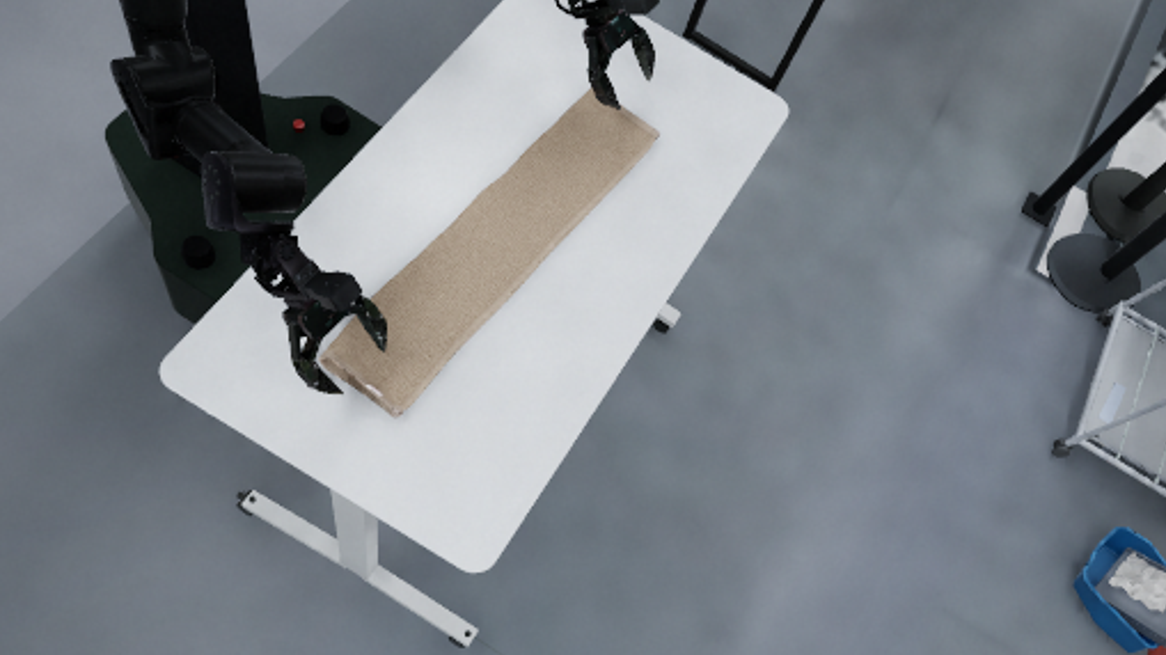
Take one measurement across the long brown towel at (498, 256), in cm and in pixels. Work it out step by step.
Physical size ~ 16.5 cm
Opposite edges: (457, 217), (525, 281)
Size in pixels = sqrt((525 - 457)**2 + (281 - 217)**2) = 93 px
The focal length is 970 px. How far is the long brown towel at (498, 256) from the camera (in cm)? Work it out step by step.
Depth = focal length * physical size / size in pixels = 970 * 16.5 / 93 = 172.1 cm
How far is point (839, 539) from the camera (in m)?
2.51
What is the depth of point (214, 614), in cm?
211.4
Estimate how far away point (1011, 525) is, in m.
2.64
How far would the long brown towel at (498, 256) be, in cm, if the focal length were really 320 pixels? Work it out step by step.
Depth = focal length * physical size / size in pixels = 320 * 16.5 / 93 = 56.8 cm
